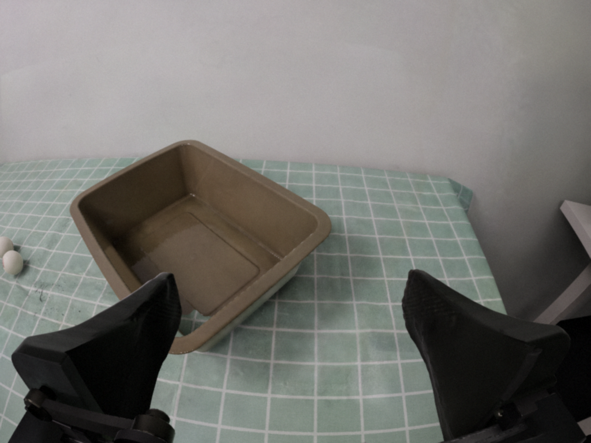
Prompt: Estimate how far from the lens the white table tennis ball at (10,267) is. I need it in inches. Reply in plain English.
Response: About 12.6 inches.

Prompt: What's the depth of the brown bin at (142,209) in this frame? I need it in inches. Reply in plain English.
Response: The depth is 17.0 inches.

Prompt: the depth at pixel (134,264)? I need it in inches. Reply in plain English.
Response: Roughly 15.0 inches from the viewpoint.

